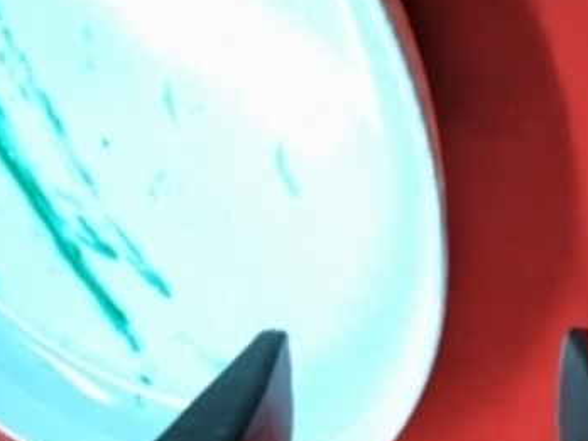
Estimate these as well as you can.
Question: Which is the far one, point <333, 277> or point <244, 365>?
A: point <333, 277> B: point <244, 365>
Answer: A

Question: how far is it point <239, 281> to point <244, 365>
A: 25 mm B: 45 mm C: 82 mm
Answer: C

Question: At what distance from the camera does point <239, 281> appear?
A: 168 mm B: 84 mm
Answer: A

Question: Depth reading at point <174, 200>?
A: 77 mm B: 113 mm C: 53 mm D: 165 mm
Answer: D

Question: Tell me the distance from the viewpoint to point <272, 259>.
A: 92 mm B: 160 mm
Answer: B

